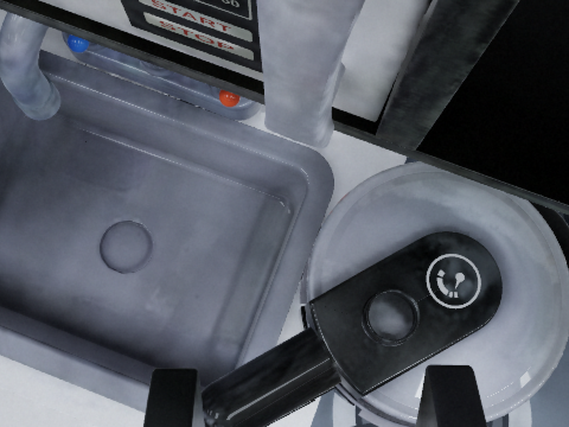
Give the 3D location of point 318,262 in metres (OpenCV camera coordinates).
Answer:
(0.016, 0.024, 0.345)

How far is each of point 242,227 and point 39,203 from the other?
0.15m

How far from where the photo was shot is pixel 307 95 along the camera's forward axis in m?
0.15

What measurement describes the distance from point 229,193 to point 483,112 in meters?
0.30

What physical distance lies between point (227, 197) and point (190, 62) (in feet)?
0.92

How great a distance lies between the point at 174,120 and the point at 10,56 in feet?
0.53

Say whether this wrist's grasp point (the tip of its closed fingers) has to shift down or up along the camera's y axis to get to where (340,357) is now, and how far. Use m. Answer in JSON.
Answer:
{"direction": "down", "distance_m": 0.034}

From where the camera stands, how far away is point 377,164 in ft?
1.48

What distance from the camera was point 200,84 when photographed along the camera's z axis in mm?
436

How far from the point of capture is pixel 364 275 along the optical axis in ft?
1.08

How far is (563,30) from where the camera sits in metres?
0.25

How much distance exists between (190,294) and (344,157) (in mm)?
150

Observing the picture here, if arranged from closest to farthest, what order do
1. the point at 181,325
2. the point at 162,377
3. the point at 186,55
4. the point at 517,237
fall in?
the point at 162,377, the point at 186,55, the point at 517,237, the point at 181,325

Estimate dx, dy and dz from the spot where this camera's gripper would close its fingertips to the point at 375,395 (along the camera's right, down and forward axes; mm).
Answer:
(38, 53, 210)

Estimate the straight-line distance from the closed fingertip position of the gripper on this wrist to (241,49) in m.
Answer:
0.13

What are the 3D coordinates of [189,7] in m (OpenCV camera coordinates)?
(-0.027, -0.059, 0.203)

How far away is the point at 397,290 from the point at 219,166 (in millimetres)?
219

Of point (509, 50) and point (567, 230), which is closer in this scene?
point (509, 50)

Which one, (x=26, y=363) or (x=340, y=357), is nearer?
(x=340, y=357)

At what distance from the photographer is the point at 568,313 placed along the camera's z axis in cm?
34.7

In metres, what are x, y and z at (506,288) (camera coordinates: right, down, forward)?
(0.106, 0.036, 0.341)

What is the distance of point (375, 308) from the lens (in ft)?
1.07

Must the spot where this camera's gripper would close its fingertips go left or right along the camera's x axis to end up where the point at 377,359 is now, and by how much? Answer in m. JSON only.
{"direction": "right", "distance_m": 0.038}

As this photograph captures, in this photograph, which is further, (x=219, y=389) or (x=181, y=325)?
(x=181, y=325)

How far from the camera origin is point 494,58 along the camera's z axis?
244mm

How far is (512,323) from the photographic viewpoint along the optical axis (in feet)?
1.11

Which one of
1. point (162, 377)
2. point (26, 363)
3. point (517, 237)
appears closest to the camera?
point (162, 377)
